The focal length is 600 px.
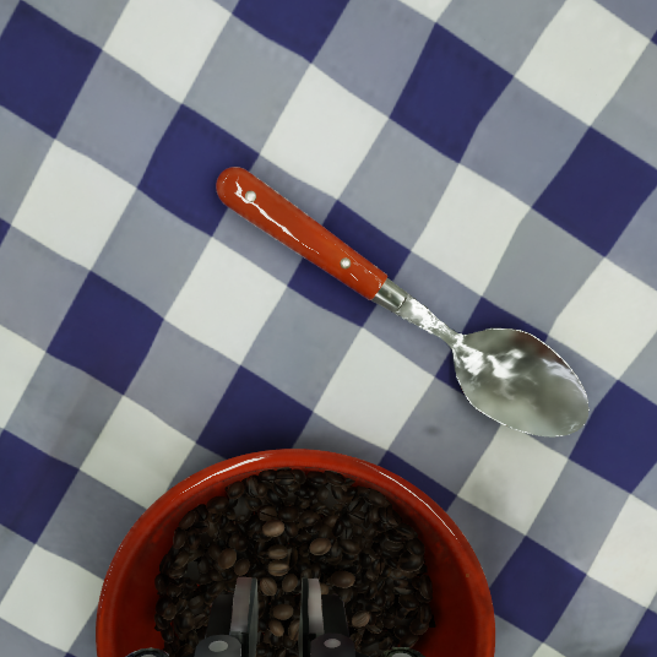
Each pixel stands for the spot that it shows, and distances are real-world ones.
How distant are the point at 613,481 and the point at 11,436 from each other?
29.3 cm

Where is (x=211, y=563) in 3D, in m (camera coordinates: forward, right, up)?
(0.268, -0.055, -0.109)

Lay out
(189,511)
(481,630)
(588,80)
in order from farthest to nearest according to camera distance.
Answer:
(588,80) > (189,511) > (481,630)

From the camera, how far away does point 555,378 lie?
0.275m

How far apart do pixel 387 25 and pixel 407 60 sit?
17 mm

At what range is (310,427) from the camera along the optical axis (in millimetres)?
285

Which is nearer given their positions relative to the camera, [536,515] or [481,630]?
[481,630]

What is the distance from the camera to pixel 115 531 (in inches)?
11.10

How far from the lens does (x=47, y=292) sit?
0.888ft

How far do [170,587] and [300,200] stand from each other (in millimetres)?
186

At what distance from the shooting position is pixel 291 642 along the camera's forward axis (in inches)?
10.69

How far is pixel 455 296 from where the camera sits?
0.284 m

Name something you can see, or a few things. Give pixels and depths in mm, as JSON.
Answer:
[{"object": "red bowl", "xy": [140, 560], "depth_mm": 238}, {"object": "spoon", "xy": [509, 390], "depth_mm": 283}]

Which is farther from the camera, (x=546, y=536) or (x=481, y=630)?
(x=546, y=536)

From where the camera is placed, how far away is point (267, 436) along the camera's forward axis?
283 millimetres

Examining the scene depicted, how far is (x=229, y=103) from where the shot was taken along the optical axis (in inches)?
10.63

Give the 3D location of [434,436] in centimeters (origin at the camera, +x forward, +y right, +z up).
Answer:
(28.9, 5.1, -5.3)

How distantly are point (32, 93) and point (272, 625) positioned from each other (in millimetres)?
264
